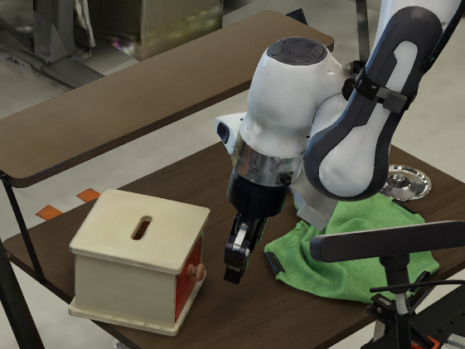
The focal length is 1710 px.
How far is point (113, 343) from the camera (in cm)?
334.7
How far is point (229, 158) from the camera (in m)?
2.582
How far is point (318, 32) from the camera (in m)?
2.654
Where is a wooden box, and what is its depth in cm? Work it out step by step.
Position in the image: (123, 269)
Opposite edges: (68, 246), (205, 275)
Apparent span = sqrt((205 - 68)^2 + (275 - 246)^2) = 140 px
Physical span ≈ 18.6 cm
Depth = focal length * physical span / apparent span = 1710 * 18.6 / 140 = 227.2 cm
